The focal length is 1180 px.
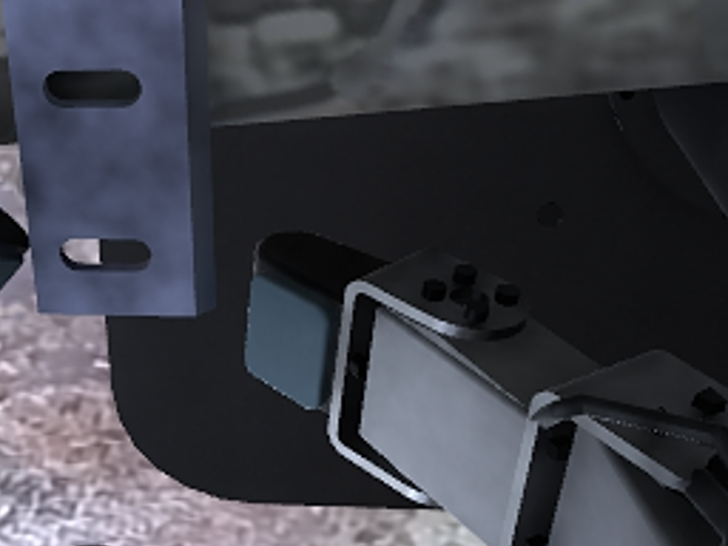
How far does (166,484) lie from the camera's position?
118.7 cm

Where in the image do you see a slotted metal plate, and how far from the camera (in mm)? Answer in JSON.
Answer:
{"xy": [135, 183], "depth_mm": 198}

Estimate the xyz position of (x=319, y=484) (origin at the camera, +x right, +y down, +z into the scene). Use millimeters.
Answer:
(-27, 120, 683)

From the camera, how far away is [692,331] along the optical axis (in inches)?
25.20

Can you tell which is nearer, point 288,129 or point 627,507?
point 627,507

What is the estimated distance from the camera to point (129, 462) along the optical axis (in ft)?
3.841

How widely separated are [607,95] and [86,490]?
790 mm

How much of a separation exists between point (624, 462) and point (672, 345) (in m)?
0.494

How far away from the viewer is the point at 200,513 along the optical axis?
1.206 meters

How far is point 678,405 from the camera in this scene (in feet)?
0.561

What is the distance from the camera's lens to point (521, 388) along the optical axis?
182 millimetres

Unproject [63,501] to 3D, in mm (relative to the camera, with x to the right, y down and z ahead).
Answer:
(-309, 237, 1194)

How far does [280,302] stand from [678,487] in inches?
2.95

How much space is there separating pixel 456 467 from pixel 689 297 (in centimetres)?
46.2

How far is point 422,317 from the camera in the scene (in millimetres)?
190

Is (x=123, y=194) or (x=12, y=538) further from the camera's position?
(x=12, y=538)

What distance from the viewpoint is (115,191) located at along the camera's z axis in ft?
0.652

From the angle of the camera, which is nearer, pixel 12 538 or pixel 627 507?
pixel 627 507
